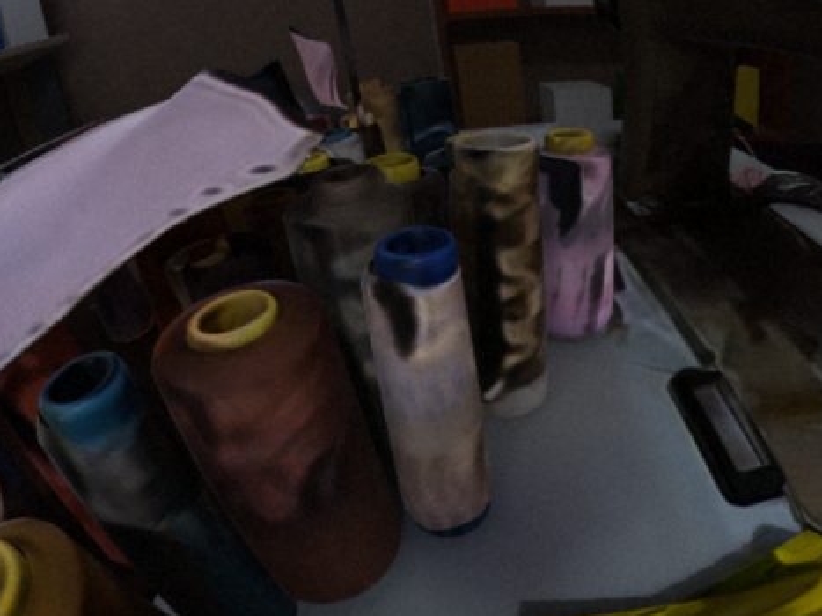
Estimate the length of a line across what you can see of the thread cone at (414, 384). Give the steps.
Actual size ≈ 2.8 cm
Endpoints: (380, 390), (476, 375)
Apparent size = sqrt((476 - 380)^2 + (390 - 375)^2) = 97 px
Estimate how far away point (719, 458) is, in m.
0.166
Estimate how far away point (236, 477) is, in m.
0.110
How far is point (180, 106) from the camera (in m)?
0.168
